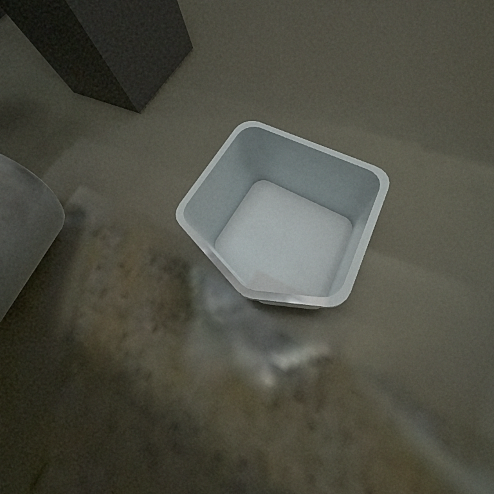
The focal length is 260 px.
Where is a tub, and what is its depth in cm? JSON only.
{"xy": [257, 212], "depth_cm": 26.4}
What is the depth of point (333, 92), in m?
0.312
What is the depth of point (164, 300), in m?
0.249
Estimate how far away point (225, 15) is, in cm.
41.1
